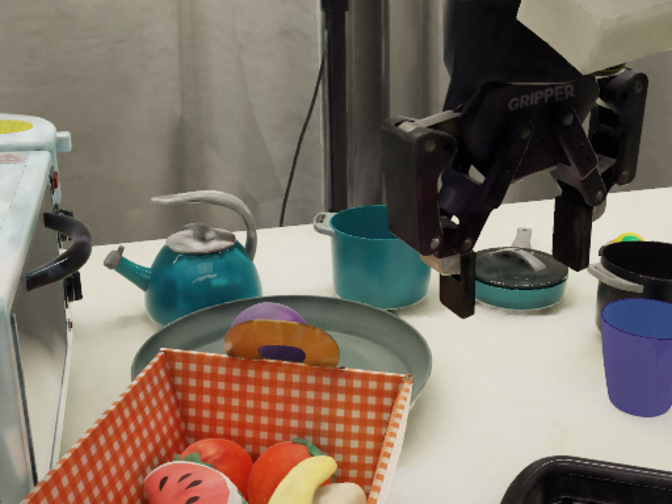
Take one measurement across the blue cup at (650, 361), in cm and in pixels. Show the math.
Real size ≈ 10.0 cm
Edges: (650, 299), (650, 417)
Size in pixels = 417 - 299 = 118 px
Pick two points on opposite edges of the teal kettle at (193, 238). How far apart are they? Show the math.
Real size ≈ 6.8 cm
Edges: (168, 238), (236, 238)
Size in pixels = 236 - 168 = 68 px
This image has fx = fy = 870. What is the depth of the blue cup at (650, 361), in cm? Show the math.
Distance from the camera = focal length · real size / size in pixels = 870 · 10.0 / 118 = 73.7 cm
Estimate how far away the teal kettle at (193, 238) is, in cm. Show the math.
Distance from the camera = focal length · real size / size in pixels = 870 · 6.8 / 68 = 87.0 cm
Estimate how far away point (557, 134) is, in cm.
40.4
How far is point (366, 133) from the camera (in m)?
1.725
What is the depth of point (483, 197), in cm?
38.9
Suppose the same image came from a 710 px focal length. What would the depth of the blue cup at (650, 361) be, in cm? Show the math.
Distance from the camera = focal length · real size / size in pixels = 710 · 10.0 / 118 = 60.2 cm
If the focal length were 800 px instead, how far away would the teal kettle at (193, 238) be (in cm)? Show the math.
Distance from the camera = focal length · real size / size in pixels = 800 · 6.8 / 68 = 80.0 cm
